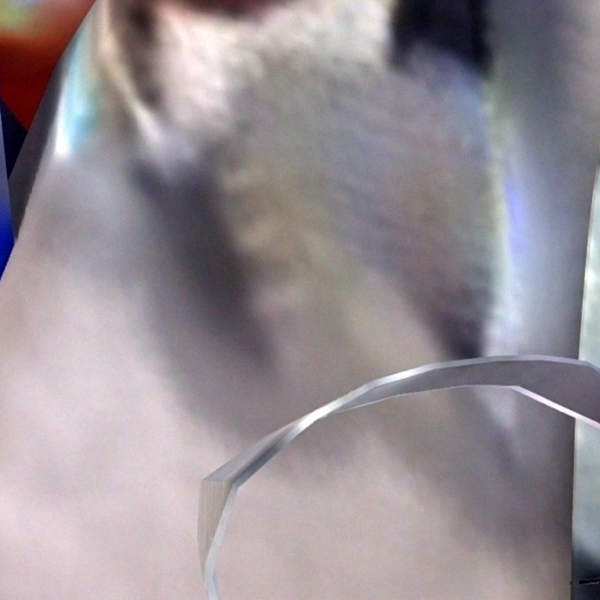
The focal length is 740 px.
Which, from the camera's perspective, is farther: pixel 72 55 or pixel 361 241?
pixel 72 55

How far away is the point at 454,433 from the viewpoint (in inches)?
7.79

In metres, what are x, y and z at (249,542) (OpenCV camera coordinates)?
(-0.014, 0.068, 0.206)

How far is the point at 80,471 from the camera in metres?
0.218

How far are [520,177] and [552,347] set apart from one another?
4.6cm

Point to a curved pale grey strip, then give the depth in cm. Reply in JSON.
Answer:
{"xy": [559, 381], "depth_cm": 10.5}

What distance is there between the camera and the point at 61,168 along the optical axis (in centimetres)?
22.9

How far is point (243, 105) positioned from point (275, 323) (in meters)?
0.064

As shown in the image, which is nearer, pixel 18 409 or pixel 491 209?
pixel 491 209

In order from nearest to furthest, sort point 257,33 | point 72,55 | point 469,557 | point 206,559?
point 206,559, point 469,557, point 257,33, point 72,55

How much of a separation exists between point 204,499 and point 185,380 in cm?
14.6

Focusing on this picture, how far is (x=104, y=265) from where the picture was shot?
0.732 ft

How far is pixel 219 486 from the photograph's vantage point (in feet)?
0.227

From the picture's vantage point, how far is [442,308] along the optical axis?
197 millimetres

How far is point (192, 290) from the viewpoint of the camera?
21.6 centimetres

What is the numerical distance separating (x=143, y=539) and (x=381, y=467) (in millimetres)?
73

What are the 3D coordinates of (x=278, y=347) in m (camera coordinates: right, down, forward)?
(-0.006, 0.013, 0.209)

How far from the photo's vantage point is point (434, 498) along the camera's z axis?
0.647 ft
